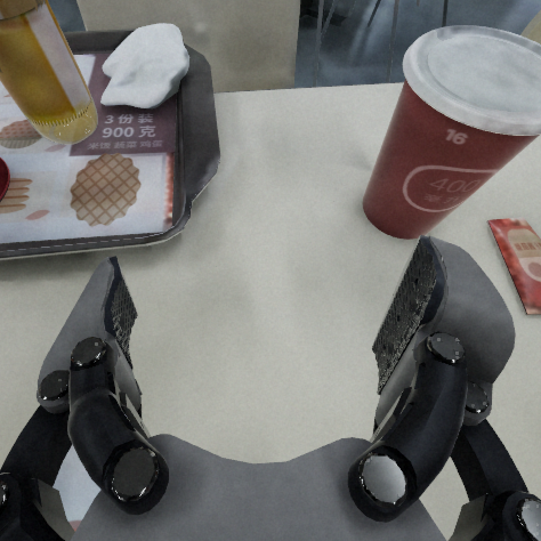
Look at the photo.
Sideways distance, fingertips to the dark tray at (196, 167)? 5.3 cm left
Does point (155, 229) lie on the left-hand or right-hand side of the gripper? left
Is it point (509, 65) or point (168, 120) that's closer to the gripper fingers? point (509, 65)
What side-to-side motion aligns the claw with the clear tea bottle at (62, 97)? 15.8 cm left
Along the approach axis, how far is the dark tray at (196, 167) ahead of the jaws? ~14.8 cm
